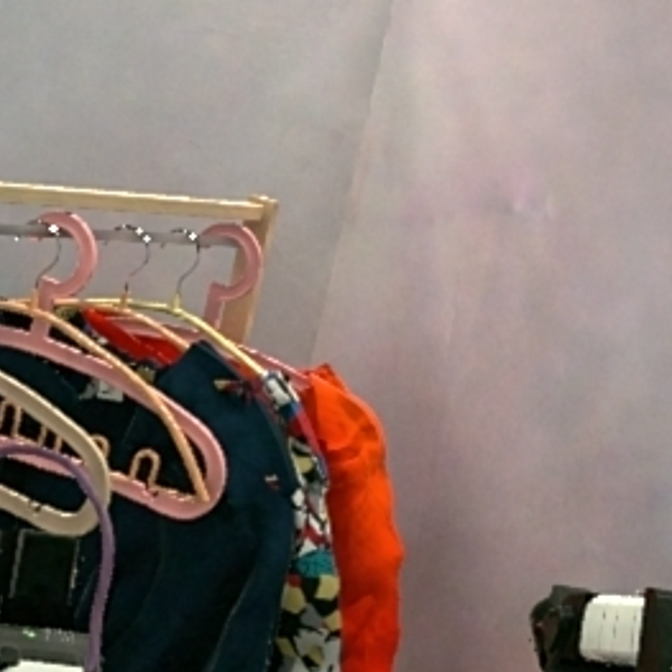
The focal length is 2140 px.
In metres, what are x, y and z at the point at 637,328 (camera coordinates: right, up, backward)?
(0.298, 0.008, -2.113)

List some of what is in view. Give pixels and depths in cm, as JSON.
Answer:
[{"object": "wooden clothes rack", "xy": [233, 320], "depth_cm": 225.7}, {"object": "beige hanger", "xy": [98, 479], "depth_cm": 177.1}]

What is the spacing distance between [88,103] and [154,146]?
103 mm

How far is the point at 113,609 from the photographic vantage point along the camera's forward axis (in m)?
2.078

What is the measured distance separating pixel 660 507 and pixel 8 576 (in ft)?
2.754

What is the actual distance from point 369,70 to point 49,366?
602 millimetres

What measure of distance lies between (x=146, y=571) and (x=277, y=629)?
0.460ft

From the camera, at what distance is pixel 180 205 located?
210.8 cm

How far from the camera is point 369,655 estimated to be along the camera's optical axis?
2.095 meters

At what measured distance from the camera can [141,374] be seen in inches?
82.44

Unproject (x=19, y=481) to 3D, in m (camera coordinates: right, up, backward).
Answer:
(-0.315, -0.145, -2.146)

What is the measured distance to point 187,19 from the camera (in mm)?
2282

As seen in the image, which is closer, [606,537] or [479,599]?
[606,537]

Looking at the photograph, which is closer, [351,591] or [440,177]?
[351,591]

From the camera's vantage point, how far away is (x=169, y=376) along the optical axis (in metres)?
2.028

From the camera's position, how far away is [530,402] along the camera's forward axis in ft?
7.298

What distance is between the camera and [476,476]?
228.4cm
